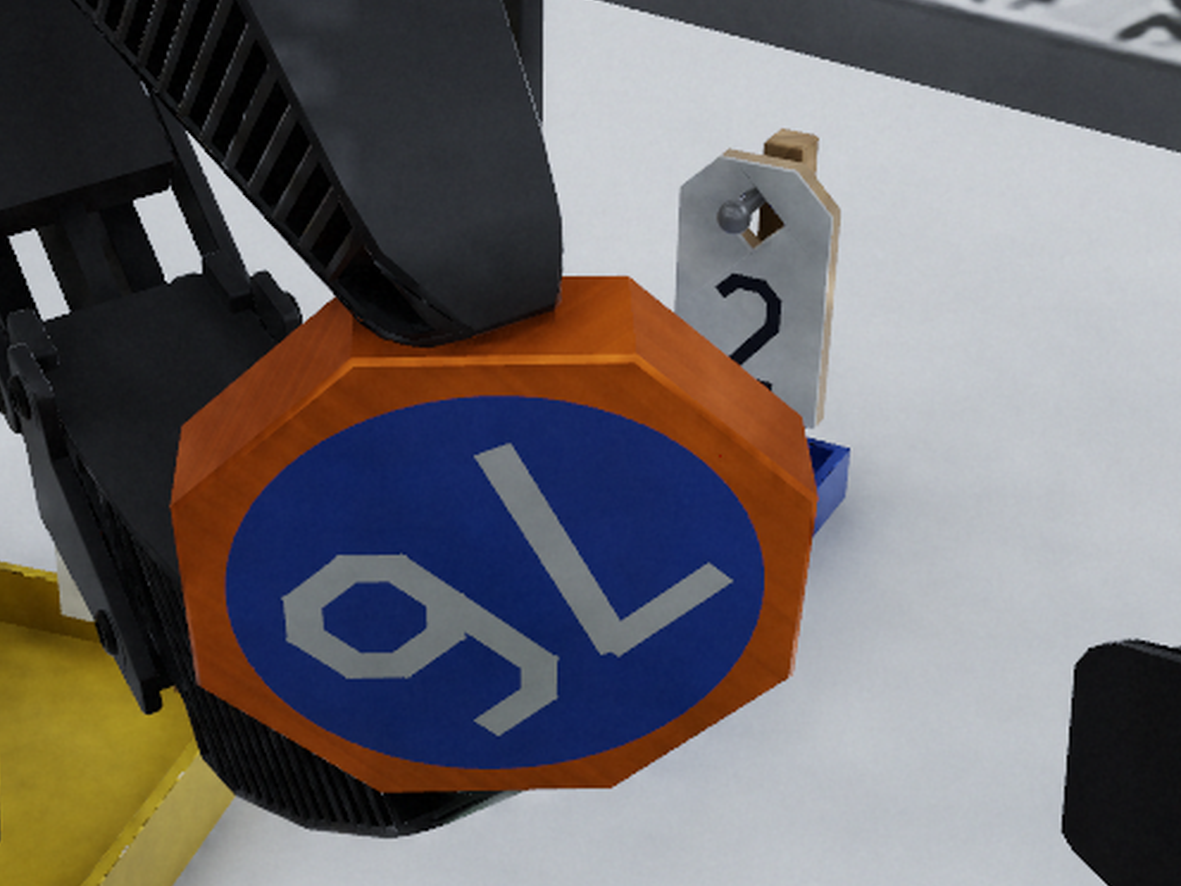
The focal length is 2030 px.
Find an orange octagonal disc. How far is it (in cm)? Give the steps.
Location: (579, 572)
Edge pixels: (178, 570), (816, 511)
Span in pixels = sqrt((816 - 178)**2 + (570 - 511)**2) = 641 px
Physical span ~ 4.4 cm
Distance from the camera = focal length * physical span / span in pixels = 2030 * 4.4 / 641 = 13.9 cm
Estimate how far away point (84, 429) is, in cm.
20.5
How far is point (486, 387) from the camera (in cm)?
13.1
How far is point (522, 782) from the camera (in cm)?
15.7
